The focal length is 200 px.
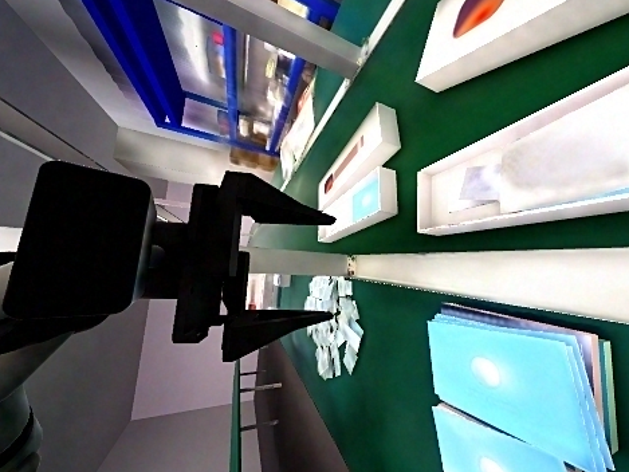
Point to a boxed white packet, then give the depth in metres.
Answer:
(561, 160), 0.123 metres

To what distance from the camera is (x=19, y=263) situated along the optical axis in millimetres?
50

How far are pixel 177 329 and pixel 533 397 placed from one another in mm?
210

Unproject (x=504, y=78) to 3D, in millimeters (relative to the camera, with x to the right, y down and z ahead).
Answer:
(174, -143, 186)

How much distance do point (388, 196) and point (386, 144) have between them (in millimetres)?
77

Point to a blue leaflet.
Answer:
[480, 384]

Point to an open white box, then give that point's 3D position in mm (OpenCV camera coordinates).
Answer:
(452, 219), at (138, -16, 199)

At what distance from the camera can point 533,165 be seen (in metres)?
0.135

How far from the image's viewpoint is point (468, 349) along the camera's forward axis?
14.5 centimetres

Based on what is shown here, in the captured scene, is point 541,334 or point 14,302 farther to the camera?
point 541,334

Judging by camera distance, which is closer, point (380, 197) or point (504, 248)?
point (504, 248)

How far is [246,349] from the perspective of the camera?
0.123 m

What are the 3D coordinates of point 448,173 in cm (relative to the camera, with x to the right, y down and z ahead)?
(14.0, -6.4, 21.1)

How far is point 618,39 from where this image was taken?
12.7 centimetres

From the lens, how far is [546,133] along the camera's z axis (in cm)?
13.3

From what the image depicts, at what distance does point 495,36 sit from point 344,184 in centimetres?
25.4

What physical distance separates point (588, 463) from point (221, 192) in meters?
0.243

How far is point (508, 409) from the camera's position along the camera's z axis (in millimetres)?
119

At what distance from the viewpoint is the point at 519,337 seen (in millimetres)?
120

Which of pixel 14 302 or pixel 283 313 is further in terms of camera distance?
pixel 283 313
